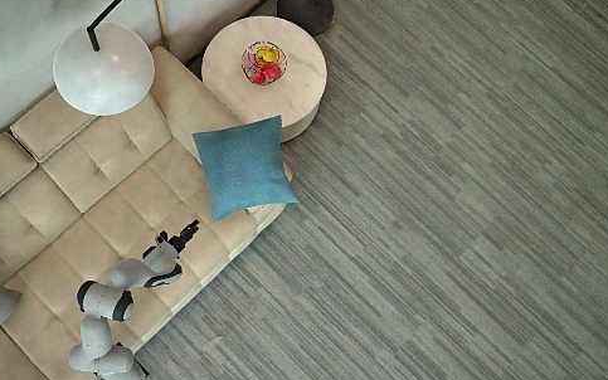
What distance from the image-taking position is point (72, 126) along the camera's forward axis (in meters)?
3.224

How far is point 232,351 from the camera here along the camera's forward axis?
12.248 feet

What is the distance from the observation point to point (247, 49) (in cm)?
396.5

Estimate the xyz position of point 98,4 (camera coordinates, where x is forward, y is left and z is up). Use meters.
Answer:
(3.064, 0.866, 0.784)

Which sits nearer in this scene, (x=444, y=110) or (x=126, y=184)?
(x=126, y=184)

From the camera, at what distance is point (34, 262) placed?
3405 millimetres

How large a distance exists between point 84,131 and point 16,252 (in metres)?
0.631

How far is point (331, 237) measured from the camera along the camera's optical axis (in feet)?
13.032

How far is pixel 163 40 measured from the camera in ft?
12.318

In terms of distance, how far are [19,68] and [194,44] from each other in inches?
50.57

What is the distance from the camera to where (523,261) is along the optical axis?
4.031 metres

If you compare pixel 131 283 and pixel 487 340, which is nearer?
pixel 131 283

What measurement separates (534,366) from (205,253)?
1.846m

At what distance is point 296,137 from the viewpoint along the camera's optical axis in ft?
13.568

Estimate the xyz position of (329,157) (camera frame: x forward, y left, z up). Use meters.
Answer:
(4.116, -0.143, 0.182)

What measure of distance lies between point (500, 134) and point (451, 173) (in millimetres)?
400

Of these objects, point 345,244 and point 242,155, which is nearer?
point 242,155
